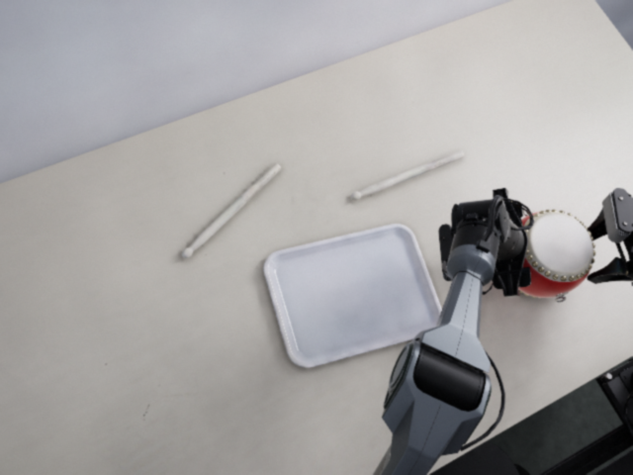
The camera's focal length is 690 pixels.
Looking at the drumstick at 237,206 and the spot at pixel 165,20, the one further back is the drumstick at 237,206.
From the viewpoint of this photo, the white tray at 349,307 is 1102 millimeters away.
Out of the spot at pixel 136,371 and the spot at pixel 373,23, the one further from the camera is the spot at pixel 373,23.
